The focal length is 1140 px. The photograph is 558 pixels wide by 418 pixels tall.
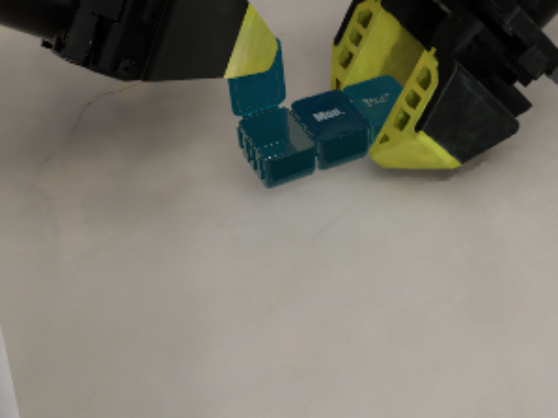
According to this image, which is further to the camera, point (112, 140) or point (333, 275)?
point (112, 140)

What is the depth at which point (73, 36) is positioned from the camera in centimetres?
49.2

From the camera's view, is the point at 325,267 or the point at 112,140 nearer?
the point at 325,267

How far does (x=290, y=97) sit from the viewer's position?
62.0 centimetres

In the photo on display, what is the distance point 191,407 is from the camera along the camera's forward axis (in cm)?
46.5

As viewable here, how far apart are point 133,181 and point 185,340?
0.372 feet

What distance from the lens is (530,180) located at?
0.554 m

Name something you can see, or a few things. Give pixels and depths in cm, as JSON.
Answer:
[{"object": "teal pill organizer", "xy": [325, 137], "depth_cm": 54.4}]

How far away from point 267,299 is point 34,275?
11.0cm

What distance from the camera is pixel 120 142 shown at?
60.1cm

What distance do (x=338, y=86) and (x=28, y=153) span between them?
0.165 m

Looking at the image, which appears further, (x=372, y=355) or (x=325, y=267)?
(x=325, y=267)

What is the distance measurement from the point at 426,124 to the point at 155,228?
137mm

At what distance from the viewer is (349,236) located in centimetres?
53.3

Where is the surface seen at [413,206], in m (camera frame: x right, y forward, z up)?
(0.064, 0.546, 0.001)

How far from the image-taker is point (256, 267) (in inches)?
20.56

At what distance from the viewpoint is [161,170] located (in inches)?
22.85

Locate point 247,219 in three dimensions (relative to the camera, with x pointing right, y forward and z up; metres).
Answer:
(-0.015, 0.548, -0.005)
